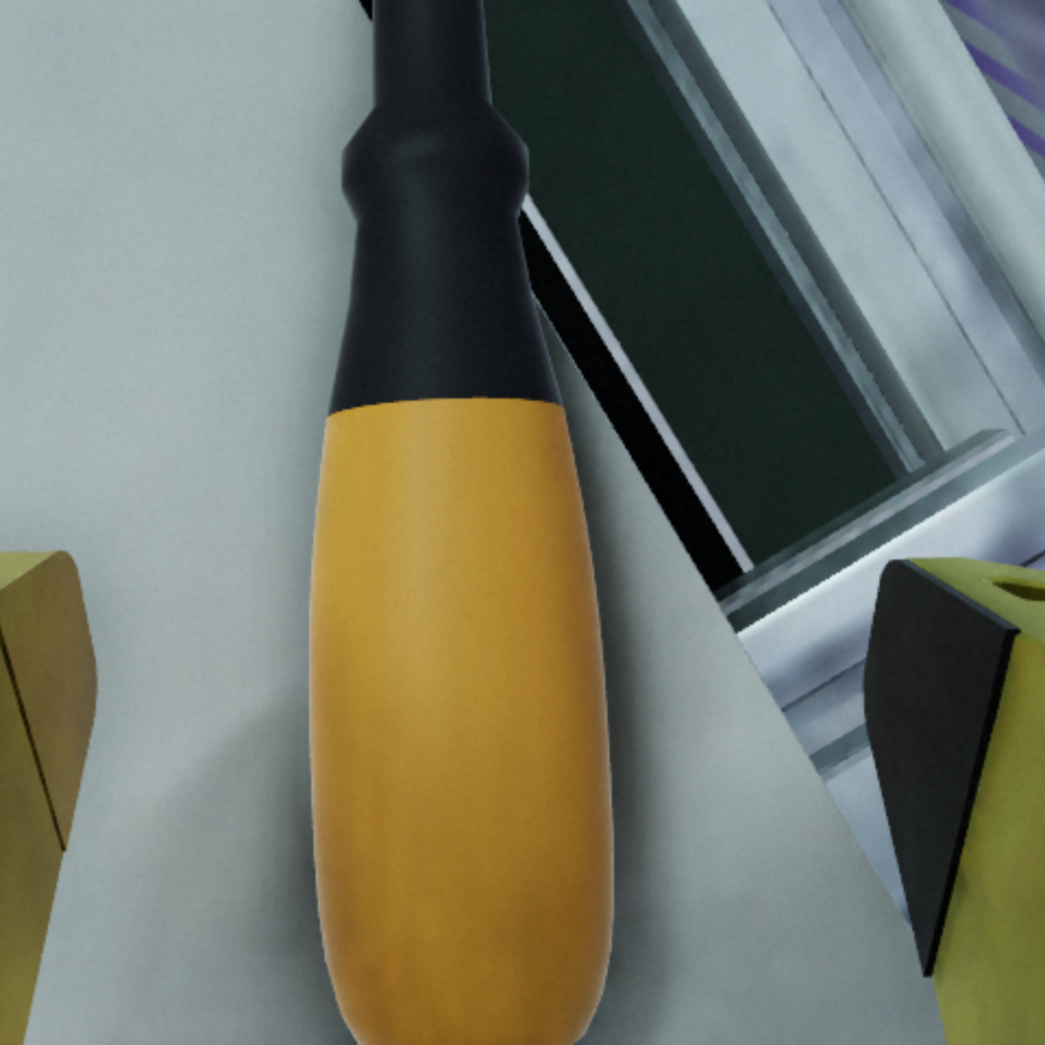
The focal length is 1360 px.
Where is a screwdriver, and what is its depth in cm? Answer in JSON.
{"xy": [436, 880], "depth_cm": 10.4}
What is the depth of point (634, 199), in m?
0.88
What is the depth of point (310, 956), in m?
0.13
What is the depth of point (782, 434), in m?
0.89
